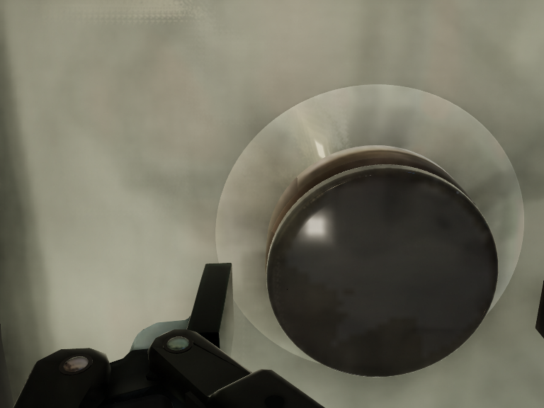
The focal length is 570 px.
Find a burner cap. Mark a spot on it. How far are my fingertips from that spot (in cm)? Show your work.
Where the fingertips would meet: at (376, 272), depth ~ 17.1 cm
Burner cap: at (344, 256), depth ~ 16.2 cm
Ahead = object depth - fingertip depth = 16.2 - 17.1 = -0.9 cm
Right of the fingertips ~ -1.1 cm
Down from the fingertips ~ -0.5 cm
Distance = sqrt(ahead**2 + right**2 + down**2) = sqrt((-0.9)**2 + (-1.1)**2 + (-0.5)**2) = 1.5 cm
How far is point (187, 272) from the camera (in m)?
0.199
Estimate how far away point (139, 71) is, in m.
0.177
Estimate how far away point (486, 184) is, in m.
0.183
